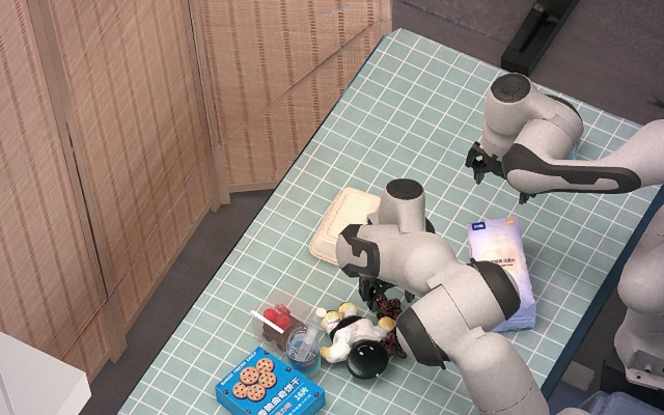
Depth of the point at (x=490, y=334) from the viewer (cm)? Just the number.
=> 351
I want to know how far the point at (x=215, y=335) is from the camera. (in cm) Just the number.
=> 422
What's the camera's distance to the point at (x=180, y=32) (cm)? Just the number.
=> 468
